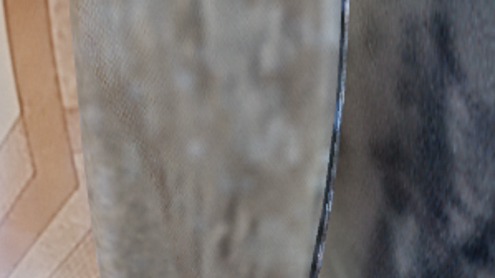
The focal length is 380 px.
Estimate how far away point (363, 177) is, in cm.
14.1
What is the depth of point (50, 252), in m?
0.18
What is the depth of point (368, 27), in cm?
12.6
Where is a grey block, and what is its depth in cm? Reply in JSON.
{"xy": [156, 45], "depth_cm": 5.8}
